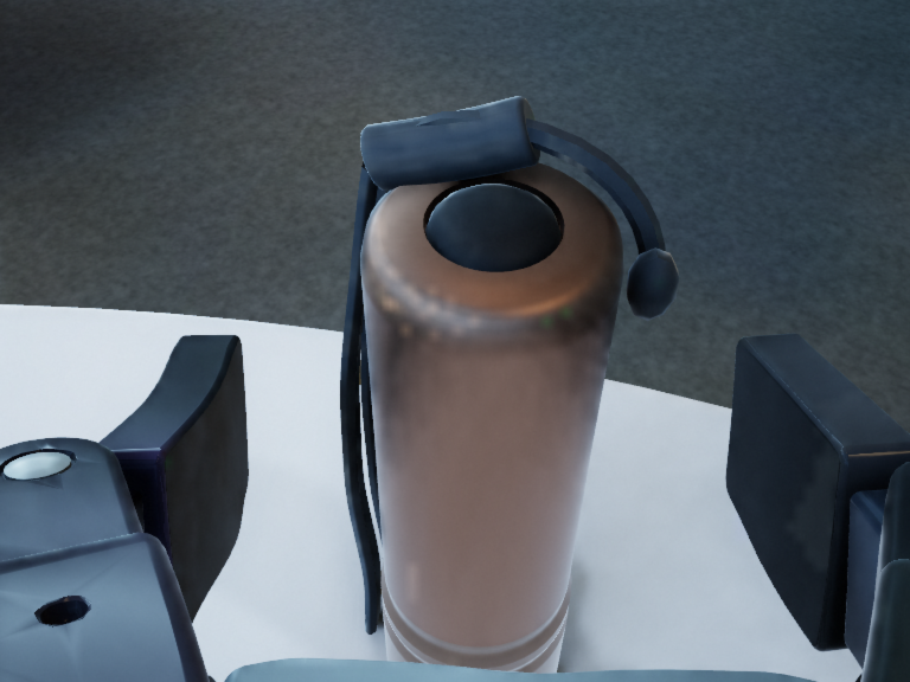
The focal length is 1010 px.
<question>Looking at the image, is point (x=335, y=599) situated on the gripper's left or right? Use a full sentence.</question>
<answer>Measured against the claw, point (x=335, y=599) lies left.</answer>
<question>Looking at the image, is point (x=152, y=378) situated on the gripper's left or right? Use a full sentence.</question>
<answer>Measured against the claw, point (x=152, y=378) lies left.</answer>
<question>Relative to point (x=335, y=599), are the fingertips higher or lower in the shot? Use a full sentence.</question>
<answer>The fingertips are higher in the shot.</answer>
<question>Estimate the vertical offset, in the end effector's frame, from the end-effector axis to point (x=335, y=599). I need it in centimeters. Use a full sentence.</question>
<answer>The up/down offset of point (x=335, y=599) from the tool axis, in the gripper frame, is 4.5cm down.</answer>
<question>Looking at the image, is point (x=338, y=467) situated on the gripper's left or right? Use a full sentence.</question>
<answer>Measured against the claw, point (x=338, y=467) lies left.</answer>
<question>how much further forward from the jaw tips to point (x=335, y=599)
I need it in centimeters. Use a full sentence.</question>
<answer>Point (x=335, y=599) lies ahead of the gripper tips, along the gripper axis, by 2.6cm.</answer>
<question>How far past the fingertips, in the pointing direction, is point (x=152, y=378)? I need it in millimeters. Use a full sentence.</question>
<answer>The forward offset of point (x=152, y=378) from the gripper's fingertips along the gripper's axis is 67mm.</answer>
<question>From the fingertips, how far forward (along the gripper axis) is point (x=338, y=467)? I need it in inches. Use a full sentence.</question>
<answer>Counting only the direction the gripper points, point (x=338, y=467) is ahead of the jaw tips by 1.9in.</answer>
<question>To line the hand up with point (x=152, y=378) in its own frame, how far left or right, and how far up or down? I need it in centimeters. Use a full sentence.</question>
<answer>To center point (x=152, y=378) on the tool axis, the gripper moves 6.4cm left and 2.0cm down.</answer>
